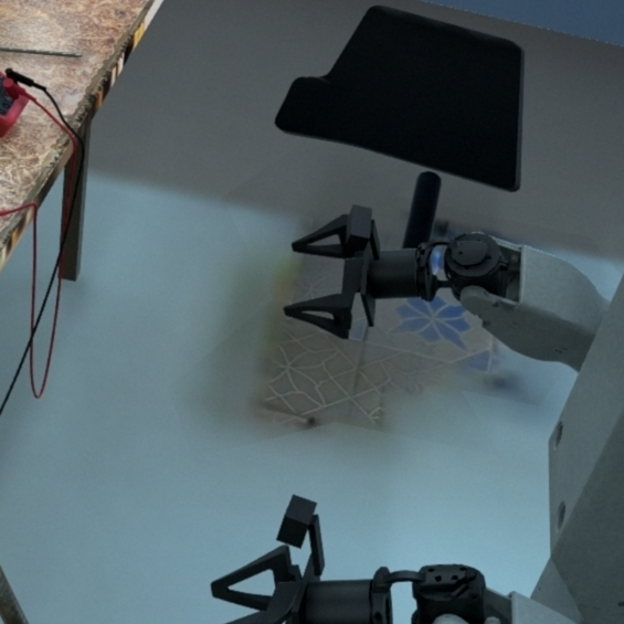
Query: Depth of pixel (540, 607) from the viewer, in meters? No need to be exact.
Result: It's 1.0 m away.
Query: Pixel (526, 292) is how far from the camera, in meters? No need to be exact.
Result: Depth: 1.4 m.
Query: Depth to pixel (508, 324), please. [meters] No need to be exact.
Result: About 1.4 m from the camera.
